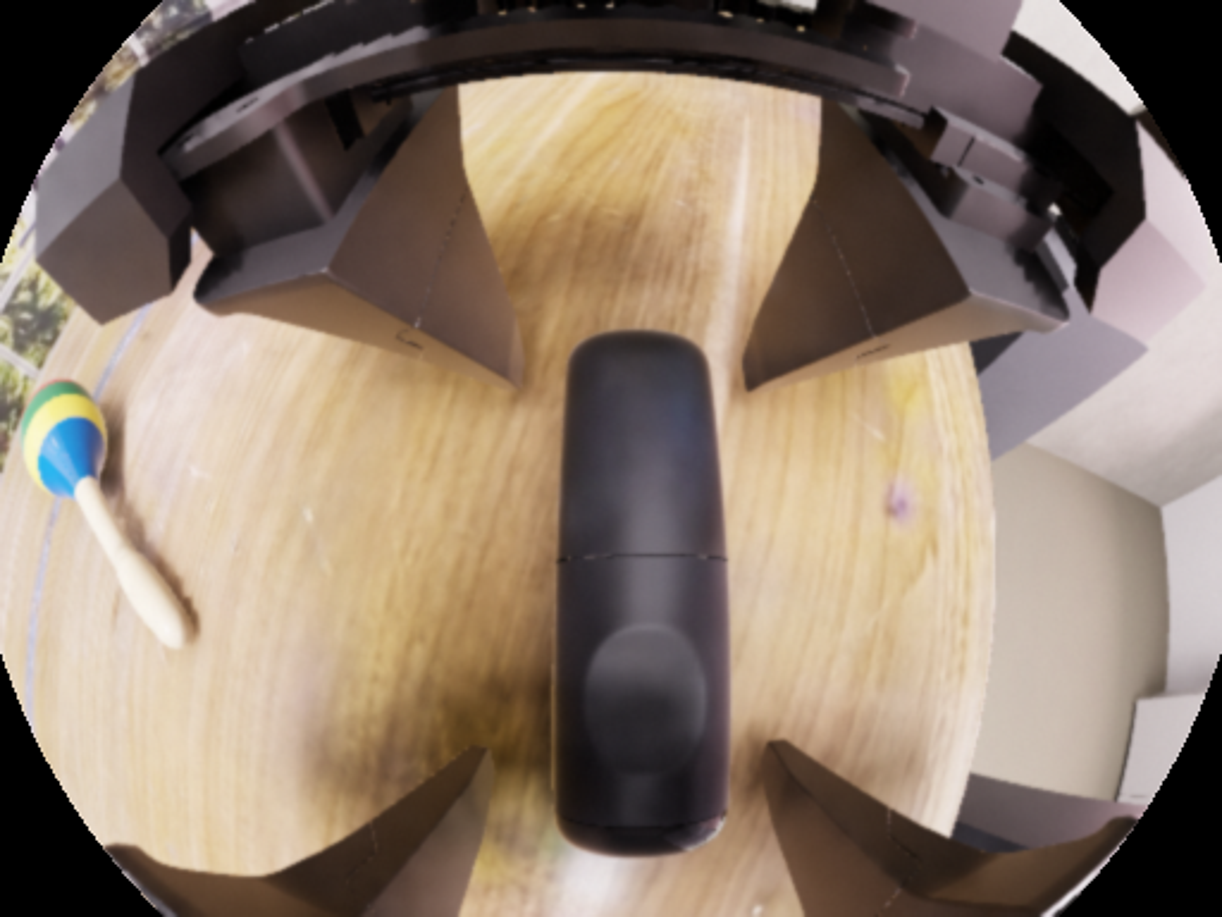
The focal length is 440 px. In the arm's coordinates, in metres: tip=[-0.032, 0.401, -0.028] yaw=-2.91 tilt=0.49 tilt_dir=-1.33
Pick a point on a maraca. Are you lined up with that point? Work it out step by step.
Maraca: pixel (161, 607)
Spot straight below the gripper: (627, 757)
Gap right in the picture: about -0.157 m
Gap up in the picture: about 0.019 m
Picture right, in the arm's axes = (cos(yaw), sin(yaw)) = (cos(-2.91), sin(-2.91)) = (-0.973, -0.230)
Picture up, in the arm's axes = (-sin(yaw), cos(yaw)) = (0.230, -0.973)
Move = gap right * picture right + gap up * picture up = -0.157 * (-0.973, -0.230) + 0.019 * (0.230, -0.973) = (0.157, 0.018) m
Goal = tip + move = (-0.032, 0.401) + (0.157, 0.018) = (0.125, 0.419) m
Length of the move = sqrt(0.157^2 + 0.018^2) = 0.158 m
Lined up (within 0.02 m)? 0.158 >= 0.02, so no
